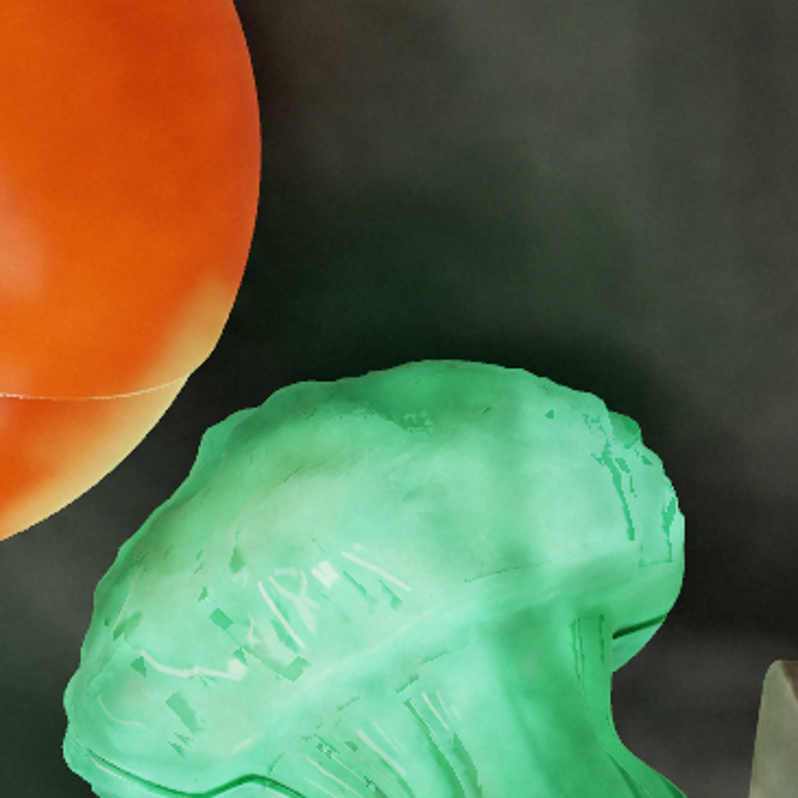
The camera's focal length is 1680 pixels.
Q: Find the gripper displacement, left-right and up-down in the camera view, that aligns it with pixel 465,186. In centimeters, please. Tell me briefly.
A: It needs 1.5cm right and 3.1cm up.
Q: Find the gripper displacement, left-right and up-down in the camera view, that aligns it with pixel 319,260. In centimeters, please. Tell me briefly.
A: It needs 0.2cm right and 2.2cm up.
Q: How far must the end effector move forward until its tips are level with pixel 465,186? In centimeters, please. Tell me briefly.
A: I'd say 3.2cm.
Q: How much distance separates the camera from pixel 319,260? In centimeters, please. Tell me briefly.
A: It's 15.3cm away.
